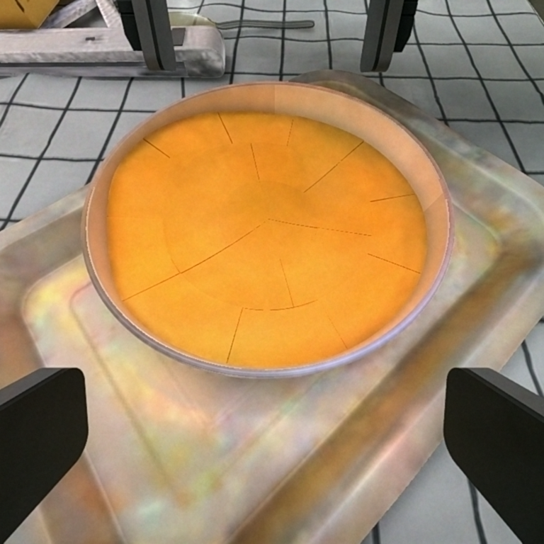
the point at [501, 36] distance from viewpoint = 23.3 cm
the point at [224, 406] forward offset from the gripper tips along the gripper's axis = 4.0 cm
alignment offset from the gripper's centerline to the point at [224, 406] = left by 1.8 cm and down by 2.9 cm
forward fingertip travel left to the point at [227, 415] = 3.8 cm
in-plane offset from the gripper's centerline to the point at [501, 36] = right by 19.8 cm and up by 21.5 cm
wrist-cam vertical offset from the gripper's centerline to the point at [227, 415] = down by 3.2 cm
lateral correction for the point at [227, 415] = left
